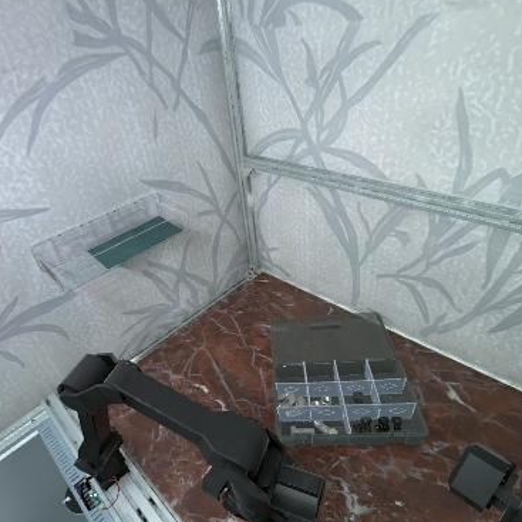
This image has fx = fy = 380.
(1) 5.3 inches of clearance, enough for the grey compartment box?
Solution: no
